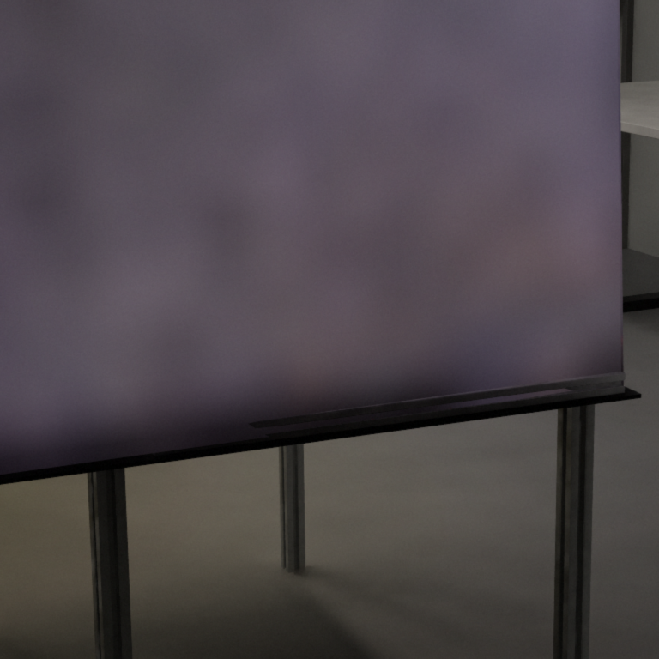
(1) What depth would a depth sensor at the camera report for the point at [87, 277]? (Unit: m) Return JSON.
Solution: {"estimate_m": 2.27}
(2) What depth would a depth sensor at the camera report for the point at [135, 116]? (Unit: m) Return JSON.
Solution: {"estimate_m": 2.26}
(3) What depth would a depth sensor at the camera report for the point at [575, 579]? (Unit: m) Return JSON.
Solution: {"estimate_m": 2.72}
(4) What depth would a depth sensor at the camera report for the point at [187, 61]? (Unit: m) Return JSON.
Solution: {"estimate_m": 2.27}
